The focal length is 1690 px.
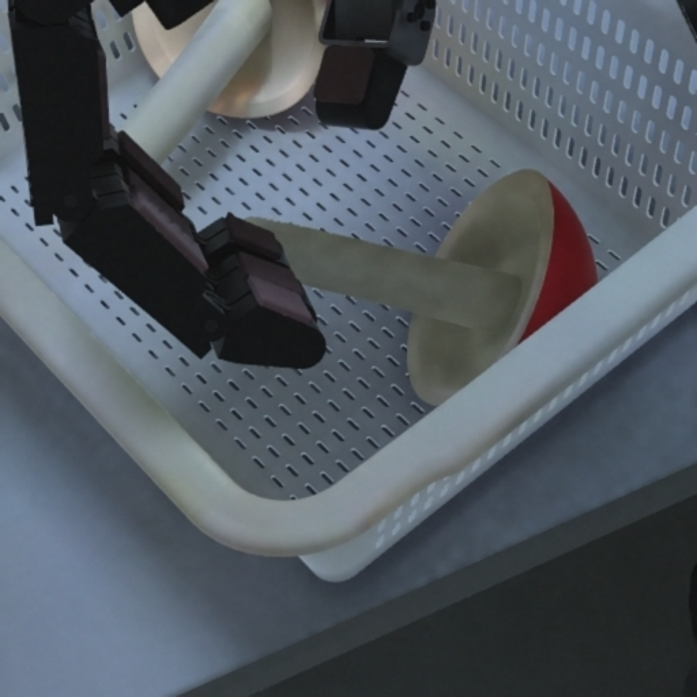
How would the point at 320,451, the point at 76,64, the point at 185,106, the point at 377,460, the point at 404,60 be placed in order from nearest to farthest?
the point at 76,64, the point at 377,460, the point at 404,60, the point at 320,451, the point at 185,106

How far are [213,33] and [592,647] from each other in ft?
2.651

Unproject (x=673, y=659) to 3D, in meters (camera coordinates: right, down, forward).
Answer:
(0.265, 0.253, 1.375)

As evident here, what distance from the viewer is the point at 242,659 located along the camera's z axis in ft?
1.990

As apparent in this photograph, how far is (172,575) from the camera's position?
0.631 m

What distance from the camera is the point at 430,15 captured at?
1.989ft

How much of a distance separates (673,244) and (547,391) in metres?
0.069

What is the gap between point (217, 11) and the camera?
73.6cm

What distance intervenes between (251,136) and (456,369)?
0.556 feet

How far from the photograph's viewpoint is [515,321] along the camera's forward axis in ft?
2.040

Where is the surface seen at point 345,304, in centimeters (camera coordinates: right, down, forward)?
(-0.1, -1.8, 68.9)

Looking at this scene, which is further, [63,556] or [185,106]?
[185,106]

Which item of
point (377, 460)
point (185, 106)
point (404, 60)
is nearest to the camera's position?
point (377, 460)

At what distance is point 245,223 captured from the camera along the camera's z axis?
59.1 centimetres

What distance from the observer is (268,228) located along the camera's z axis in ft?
2.122

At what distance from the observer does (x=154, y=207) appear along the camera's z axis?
1.665 ft

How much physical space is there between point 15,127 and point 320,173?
0.141m

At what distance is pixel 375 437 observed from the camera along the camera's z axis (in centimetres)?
64.9

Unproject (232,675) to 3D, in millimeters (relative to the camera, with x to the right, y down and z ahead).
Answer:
(-42, 118, 609)

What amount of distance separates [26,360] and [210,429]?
9.3cm

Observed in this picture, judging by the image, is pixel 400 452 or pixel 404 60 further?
pixel 404 60

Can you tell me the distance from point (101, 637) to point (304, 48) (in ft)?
0.908

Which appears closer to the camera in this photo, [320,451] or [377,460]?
[377,460]
